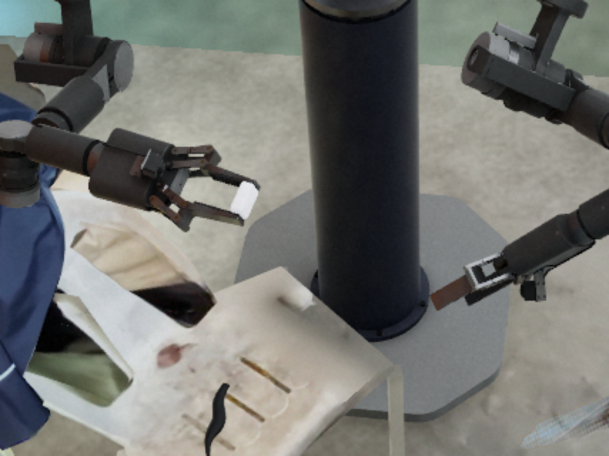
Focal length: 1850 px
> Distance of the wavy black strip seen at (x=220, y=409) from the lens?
2.65 m
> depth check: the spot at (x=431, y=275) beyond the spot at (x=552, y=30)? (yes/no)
yes
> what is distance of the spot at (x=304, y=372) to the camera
2.68 m
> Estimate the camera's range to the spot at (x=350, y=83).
2.76 m
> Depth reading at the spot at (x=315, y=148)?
2.93 m
